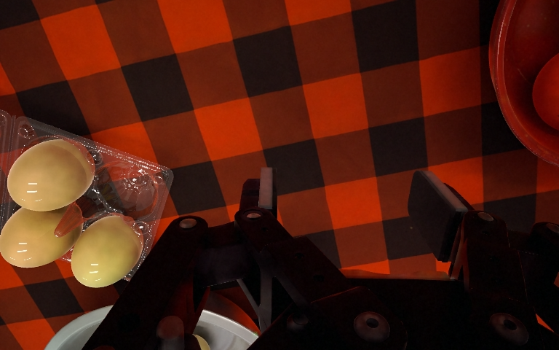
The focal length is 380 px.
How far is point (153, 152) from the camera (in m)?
0.287
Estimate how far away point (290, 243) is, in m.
0.099
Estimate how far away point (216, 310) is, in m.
0.277
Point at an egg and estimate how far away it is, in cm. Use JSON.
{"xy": [57, 180], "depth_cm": 23.6}
